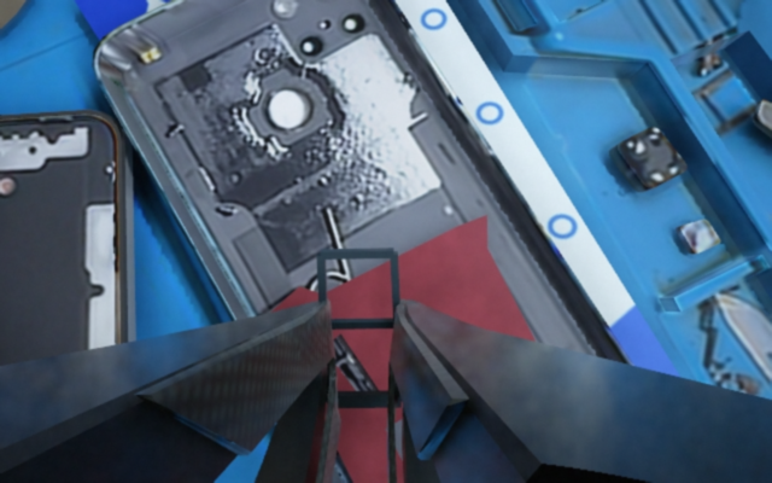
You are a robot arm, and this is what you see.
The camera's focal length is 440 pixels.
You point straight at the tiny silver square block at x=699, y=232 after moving 4in right and 0in up.
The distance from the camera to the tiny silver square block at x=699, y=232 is 5in.
